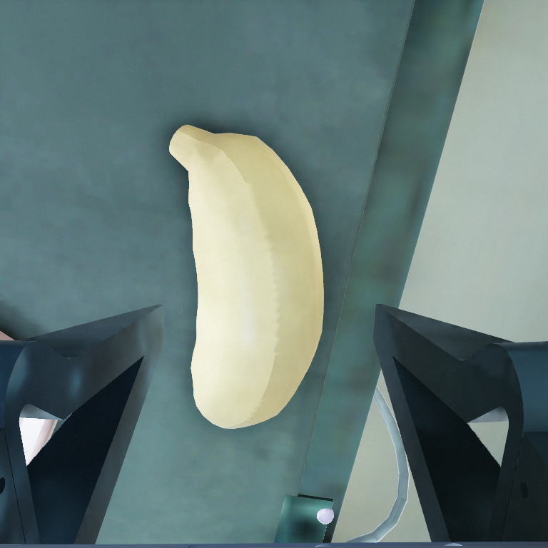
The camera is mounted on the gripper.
What is the true 3D distance from the yellow banana at (x=277, y=306) to the spot at (x=65, y=436)? Roughly is fine. Answer: Approximately 6 cm.
What is the depth separation between the spot at (x=496, y=365) and the yellow banana at (x=277, y=306), the farther of the two? Roughly is fine. Answer: Approximately 6 cm.
Guess how far the spot at (x=7, y=466) is from the lens. Roughly is fine. Answer: Approximately 8 cm.
Estimate how far from the lens the spot at (x=65, y=436) is. Roughly is fine. Answer: Approximately 12 cm.
From this vantage point, how far off is the spot at (x=105, y=439)? Roughly is fine. Answer: Approximately 11 cm.
